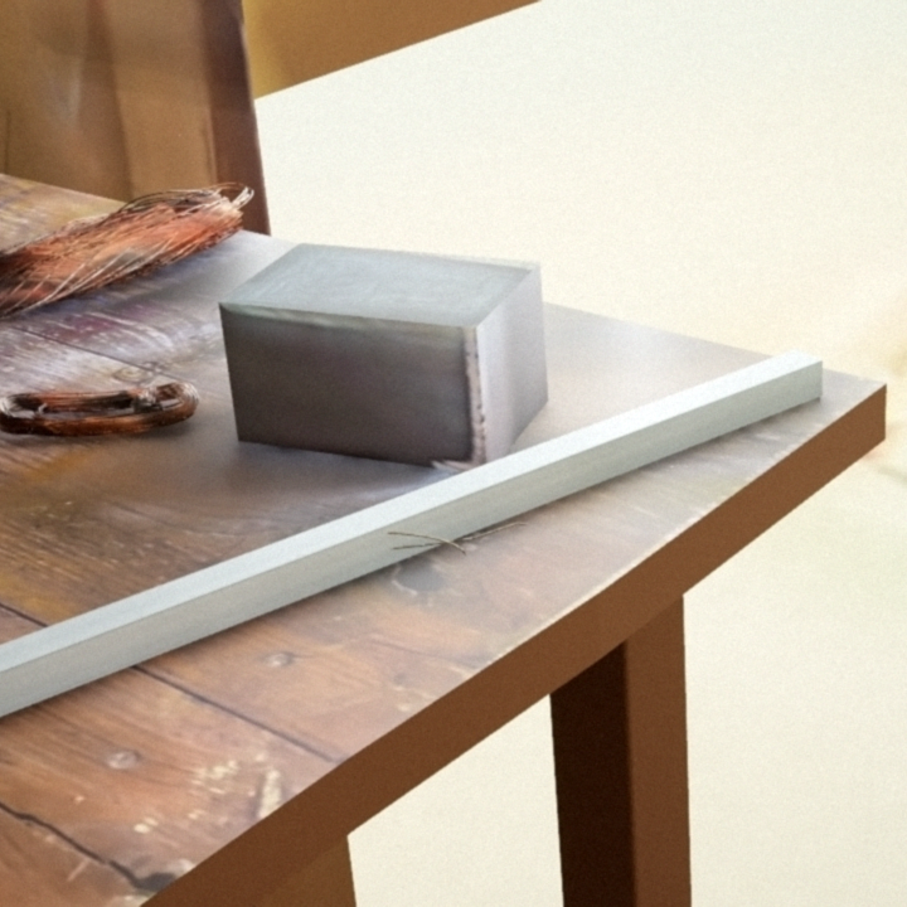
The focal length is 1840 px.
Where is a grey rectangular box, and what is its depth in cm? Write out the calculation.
Position in the image: (433, 344)
Opposite edges: (224, 344), (546, 370)
Size in pixels = √((546 - 224)² + (370 - 344)²) = 323 px
Real size ≈ 15.1 cm
Depth = focal length · real size / size in pixels = 1840 · 15.1 / 323 = 86.0 cm
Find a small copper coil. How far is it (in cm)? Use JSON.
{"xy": [37, 425], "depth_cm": 88.8}
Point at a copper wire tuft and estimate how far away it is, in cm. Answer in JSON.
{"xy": [35, 281], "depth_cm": 104.5}
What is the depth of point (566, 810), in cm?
102.9
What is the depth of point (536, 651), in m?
0.699
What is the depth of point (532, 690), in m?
0.704
